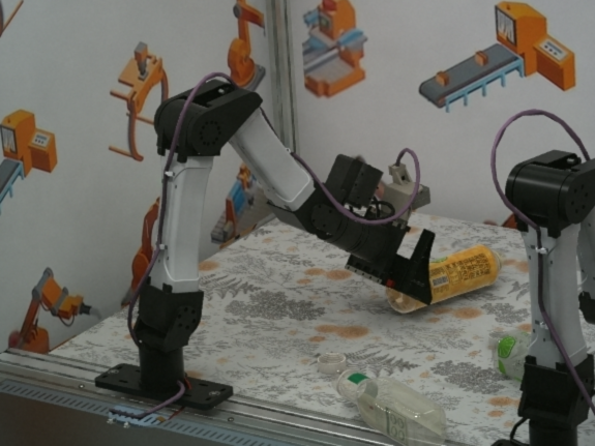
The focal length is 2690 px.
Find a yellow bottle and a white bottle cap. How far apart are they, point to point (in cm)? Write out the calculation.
Yellow bottle: pixel (467, 268), depth: about 404.7 cm
White bottle cap: pixel (338, 361), depth: about 386.5 cm
Offset across the image: about 23.2 cm
Depth offset = 404.7 - 386.5 = 18.2 cm
Total distance = sqrt(offset across the image^2 + depth offset^2) = sqrt(23.2^2 + 18.2^2) = 29.5 cm
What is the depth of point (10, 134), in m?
3.925
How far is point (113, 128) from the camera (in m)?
4.136
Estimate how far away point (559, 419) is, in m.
3.421
